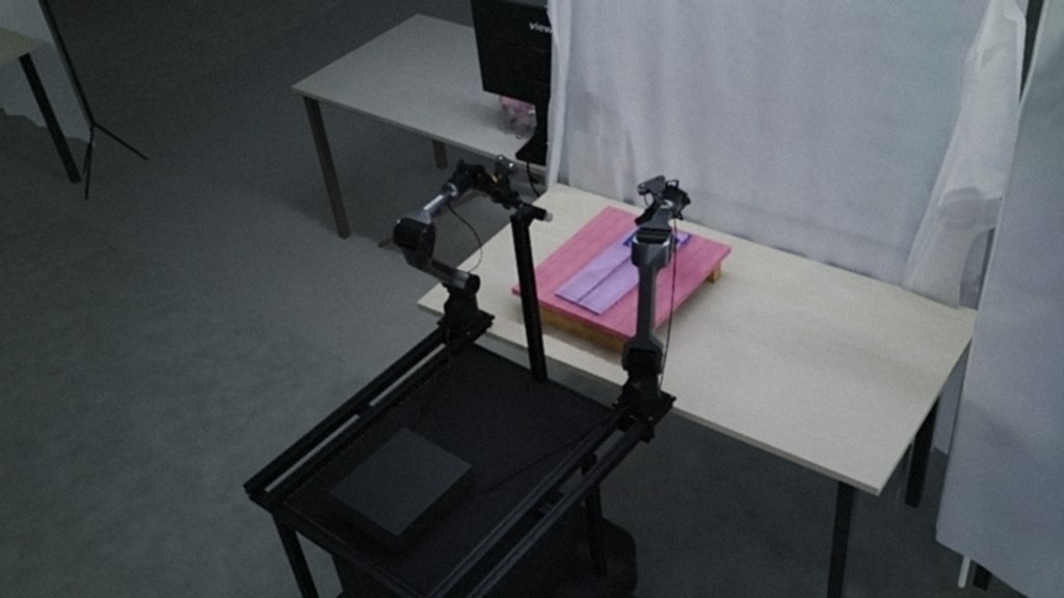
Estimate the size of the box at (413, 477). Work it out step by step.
True size: about 27.1 cm
Endpoints: (359, 529), (443, 449)
Size in pixels = sqrt((443 - 359)^2 + (529 - 449)^2) = 116 px
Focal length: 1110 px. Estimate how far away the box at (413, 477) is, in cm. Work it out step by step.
Depth = focal length * true size / size in pixels = 1110 * 27.1 / 116 = 259.3 cm
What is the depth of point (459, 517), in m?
2.586
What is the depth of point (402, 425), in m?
2.846
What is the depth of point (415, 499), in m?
2.550
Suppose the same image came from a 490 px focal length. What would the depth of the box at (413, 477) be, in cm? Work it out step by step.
Depth = focal length * true size / size in pixels = 490 * 27.1 / 116 = 114.5 cm
